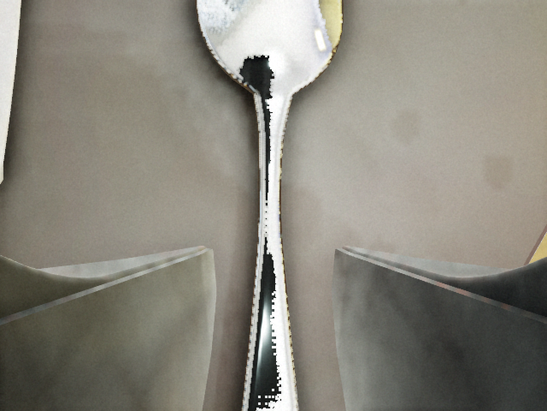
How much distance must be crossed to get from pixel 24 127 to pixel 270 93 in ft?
0.18

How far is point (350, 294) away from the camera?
9.1 centimetres

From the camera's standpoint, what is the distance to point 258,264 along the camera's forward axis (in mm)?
146

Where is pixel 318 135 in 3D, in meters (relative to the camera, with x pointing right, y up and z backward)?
(0.011, 0.017, -0.154)

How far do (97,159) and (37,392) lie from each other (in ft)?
0.37

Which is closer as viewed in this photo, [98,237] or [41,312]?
[41,312]

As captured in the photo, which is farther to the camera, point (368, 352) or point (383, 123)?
point (383, 123)

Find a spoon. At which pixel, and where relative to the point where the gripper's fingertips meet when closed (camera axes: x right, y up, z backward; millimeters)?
[277, 50], offset (1, 46, -27)

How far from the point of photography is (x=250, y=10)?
141mm

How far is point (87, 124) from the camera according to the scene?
0.14m

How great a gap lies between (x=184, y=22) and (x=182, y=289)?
88 millimetres

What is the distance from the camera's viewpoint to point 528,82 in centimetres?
16.6

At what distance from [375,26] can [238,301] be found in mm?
75

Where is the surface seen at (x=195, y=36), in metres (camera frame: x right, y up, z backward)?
(-0.018, 0.039, -0.149)

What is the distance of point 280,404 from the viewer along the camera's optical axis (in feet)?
0.48

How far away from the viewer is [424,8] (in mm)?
161

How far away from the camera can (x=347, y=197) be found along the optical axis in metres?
0.15

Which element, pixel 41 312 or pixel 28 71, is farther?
pixel 28 71
